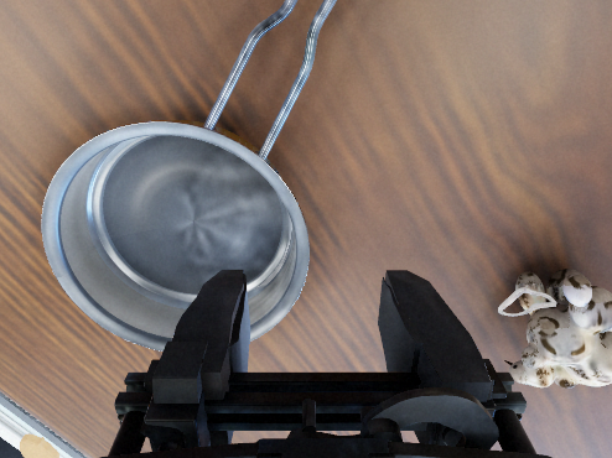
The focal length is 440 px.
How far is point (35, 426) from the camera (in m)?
0.314
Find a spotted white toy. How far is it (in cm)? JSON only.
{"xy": [576, 353], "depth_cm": 18.3}
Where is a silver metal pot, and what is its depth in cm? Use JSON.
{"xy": [128, 276], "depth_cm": 20.2}
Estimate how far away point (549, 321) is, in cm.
18.9
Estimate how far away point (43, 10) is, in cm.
15.4
